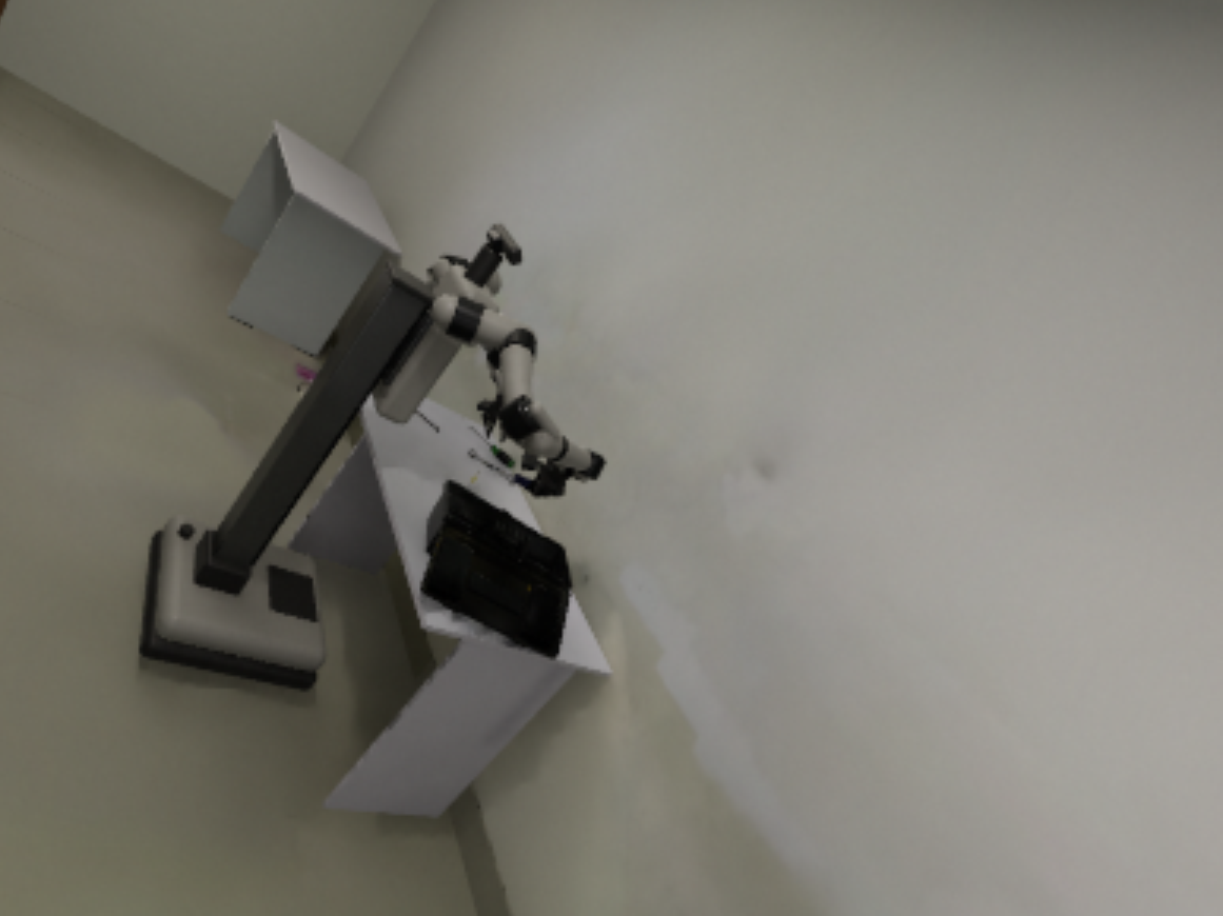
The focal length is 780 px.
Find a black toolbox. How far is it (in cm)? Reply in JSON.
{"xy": [510, 604], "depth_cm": 192.2}
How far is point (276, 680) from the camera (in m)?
2.252
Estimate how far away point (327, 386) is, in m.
1.948
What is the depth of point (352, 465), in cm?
274.7
